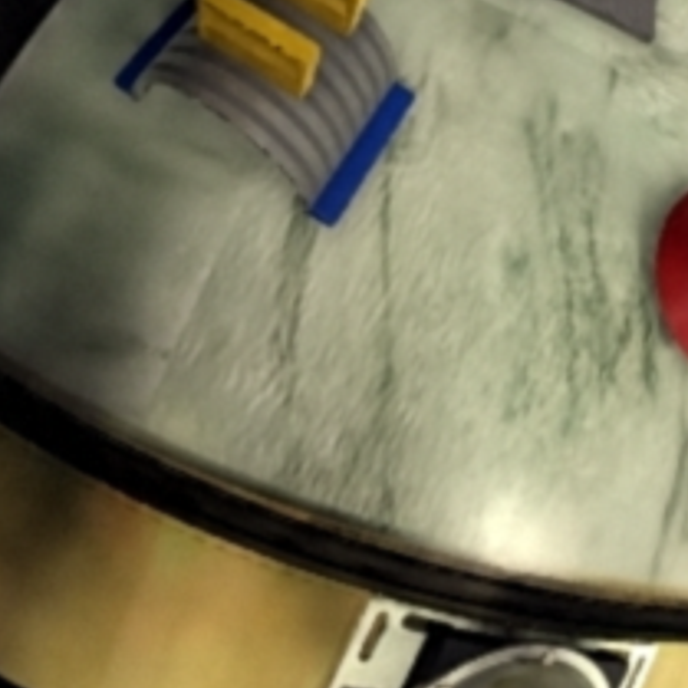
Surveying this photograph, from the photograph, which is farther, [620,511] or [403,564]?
[620,511]

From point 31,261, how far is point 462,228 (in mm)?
222

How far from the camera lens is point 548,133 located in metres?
0.321

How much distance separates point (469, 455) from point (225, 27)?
23.2cm

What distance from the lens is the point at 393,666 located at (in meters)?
0.285

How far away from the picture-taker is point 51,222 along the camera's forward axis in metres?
0.272

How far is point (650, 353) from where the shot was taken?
322mm

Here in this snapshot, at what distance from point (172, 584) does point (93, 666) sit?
6.7 cm

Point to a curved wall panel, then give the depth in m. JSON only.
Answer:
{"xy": [255, 44], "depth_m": 0.221}

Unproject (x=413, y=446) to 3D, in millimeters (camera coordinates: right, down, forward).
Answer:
(33, 51, 296)

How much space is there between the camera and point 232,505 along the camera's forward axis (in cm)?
26.4

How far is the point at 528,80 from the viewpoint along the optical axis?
1.054 feet

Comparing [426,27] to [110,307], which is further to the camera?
[426,27]

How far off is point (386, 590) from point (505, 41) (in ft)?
1.029

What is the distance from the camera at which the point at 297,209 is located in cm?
29.4

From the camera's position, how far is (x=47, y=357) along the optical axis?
0.883 ft

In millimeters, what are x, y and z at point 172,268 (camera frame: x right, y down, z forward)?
(-82, -34, 282)

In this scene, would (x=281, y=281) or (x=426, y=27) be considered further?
(x=426, y=27)
